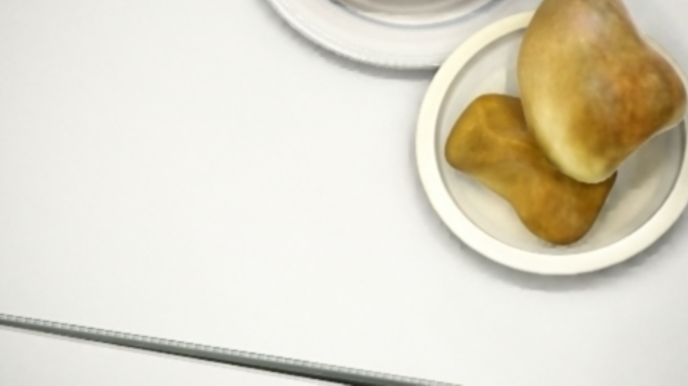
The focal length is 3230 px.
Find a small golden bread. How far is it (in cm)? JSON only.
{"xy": [599, 82], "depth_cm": 160.3}
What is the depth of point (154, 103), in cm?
170.2
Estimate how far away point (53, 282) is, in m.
1.669
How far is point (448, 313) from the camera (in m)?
1.645
